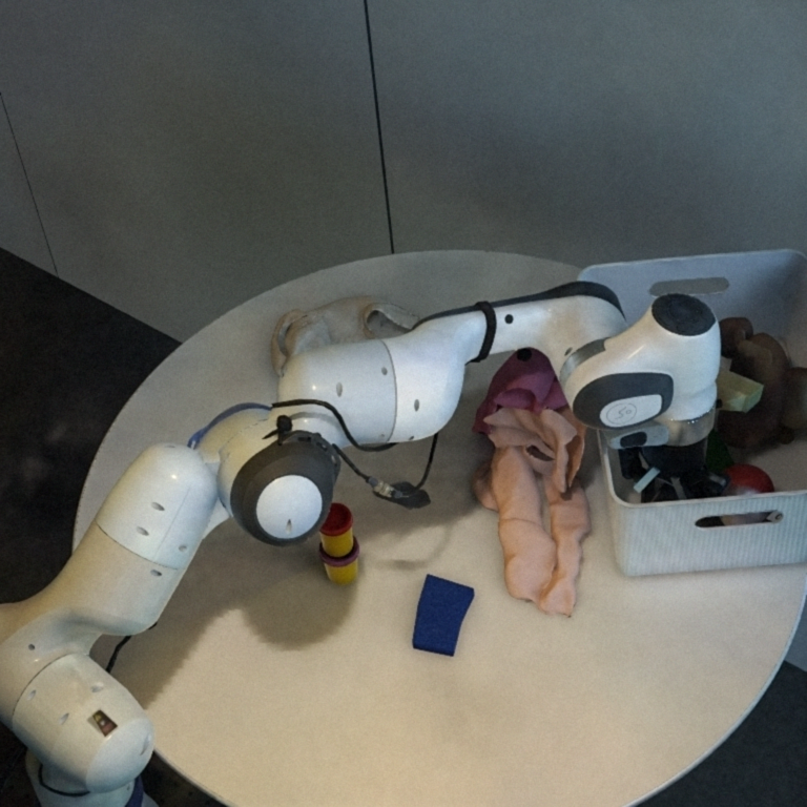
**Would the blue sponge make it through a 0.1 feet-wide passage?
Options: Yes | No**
No

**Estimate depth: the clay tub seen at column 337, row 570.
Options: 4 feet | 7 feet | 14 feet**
7 feet

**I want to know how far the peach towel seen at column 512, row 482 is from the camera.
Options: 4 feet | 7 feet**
7 feet

